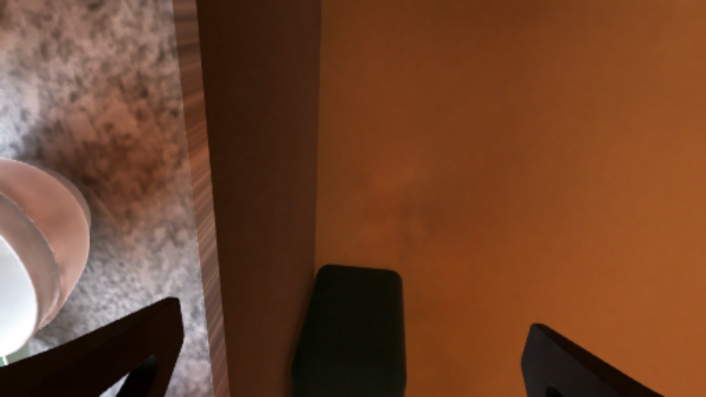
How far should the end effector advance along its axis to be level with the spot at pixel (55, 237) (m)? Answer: Approx. 0.096 metres.
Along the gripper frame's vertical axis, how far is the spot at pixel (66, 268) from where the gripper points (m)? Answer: 0.049 metres down.
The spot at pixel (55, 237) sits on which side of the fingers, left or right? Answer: Left.
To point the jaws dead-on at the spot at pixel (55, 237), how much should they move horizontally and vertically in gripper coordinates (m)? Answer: 0.155 metres left, then 0.031 metres down.
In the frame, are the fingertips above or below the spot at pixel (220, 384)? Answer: Above.
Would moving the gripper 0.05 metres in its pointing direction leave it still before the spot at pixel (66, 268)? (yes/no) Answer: Yes.
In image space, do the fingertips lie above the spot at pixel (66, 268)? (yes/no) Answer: No.
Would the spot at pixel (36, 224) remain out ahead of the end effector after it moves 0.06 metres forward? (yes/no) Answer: Yes.
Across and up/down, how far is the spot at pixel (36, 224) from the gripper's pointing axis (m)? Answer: 0.158 metres left, then 0.021 metres down.
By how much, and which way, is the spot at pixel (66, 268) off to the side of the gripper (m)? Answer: 0.153 metres left.
